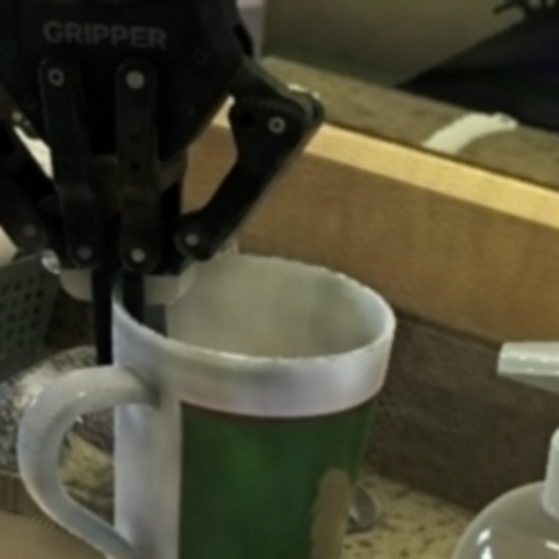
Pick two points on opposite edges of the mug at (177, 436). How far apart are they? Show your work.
Physical size ≈ 11.1 cm
Opposite edges: (28, 401), (358, 479)
Size in the image = √((358 − 28)² + (479 − 401)²) = 339 px
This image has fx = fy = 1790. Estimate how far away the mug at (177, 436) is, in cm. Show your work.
Distance from the camera = focal length × physical size ÷ size in the image = 1790 × 11.1 ÷ 339 = 58.6 cm
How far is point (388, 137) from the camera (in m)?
0.747
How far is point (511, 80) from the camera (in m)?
0.707
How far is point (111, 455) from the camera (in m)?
0.775
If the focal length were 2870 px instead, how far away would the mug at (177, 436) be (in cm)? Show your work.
Distance from the camera = focal length × physical size ÷ size in the image = 2870 × 11.1 ÷ 339 = 94.0 cm
